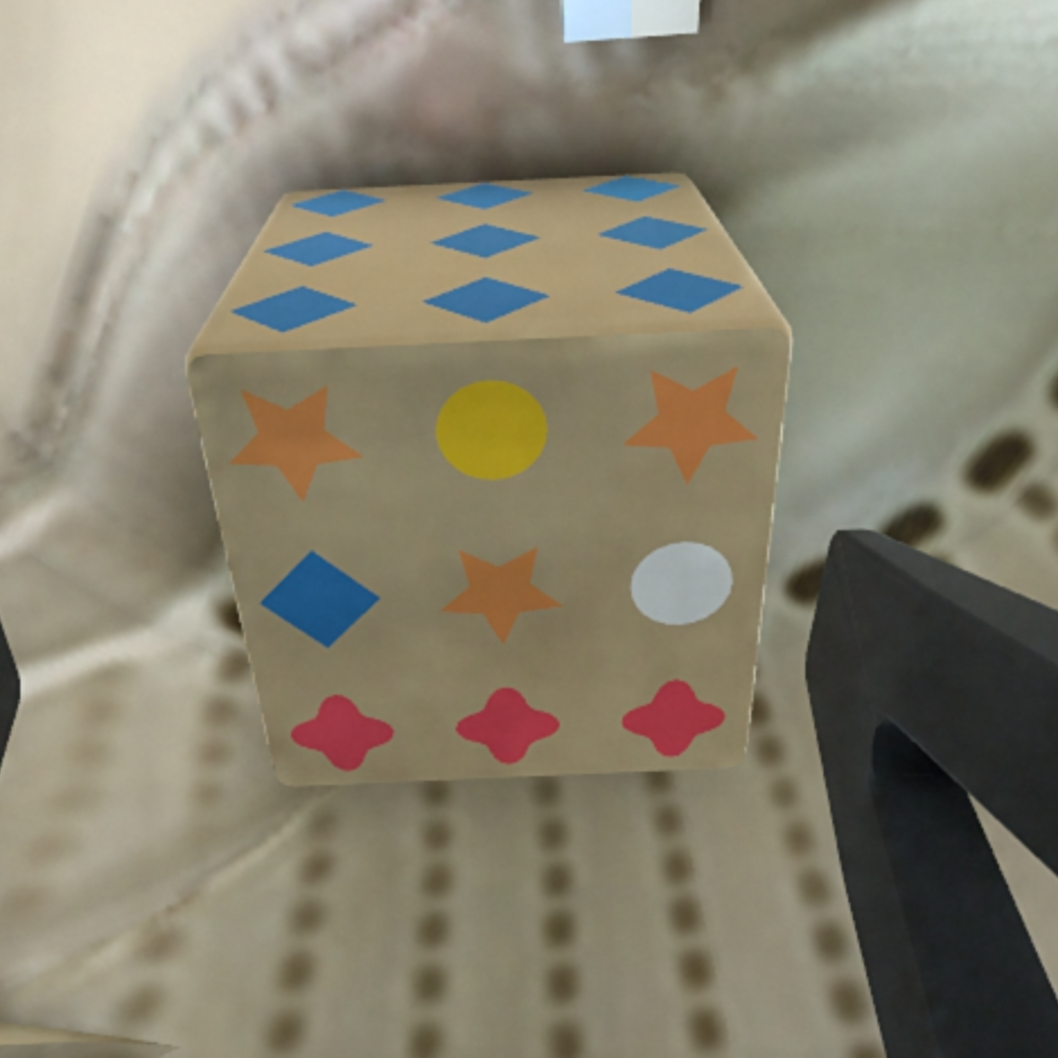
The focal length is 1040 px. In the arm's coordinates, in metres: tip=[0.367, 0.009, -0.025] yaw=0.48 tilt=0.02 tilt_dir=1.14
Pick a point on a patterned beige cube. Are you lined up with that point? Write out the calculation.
Patterned beige cube: pixel (447, 497)
Where the gripper would land: (418, 479)
Offset right in the picture ≈ 0.003 m
Offset up in the picture ≈ -0.003 m
Picture right, in the arm's axes = (cos(yaw), sin(yaw)) = (cos(0.48), sin(0.48)) = (0.887, 0.462)
Picture up, in the arm's axes = (-sin(yaw), cos(yaw)) = (-0.462, 0.887)
Move = offset right × picture right + offset up × picture up = 0.003 × (0.887, 0.462) + (-0.003) × (-0.462, 0.887) = (0.004, -0.001) m
Target = tip + move = (0.367, 0.009) + (0.004, -0.001) = (0.371, 0.008) m
Distance to move = √(0.004² + (-0.001)²) = 0.004 m
Lined up (within 0.02 m)? 0.004 < 0.02, so yes
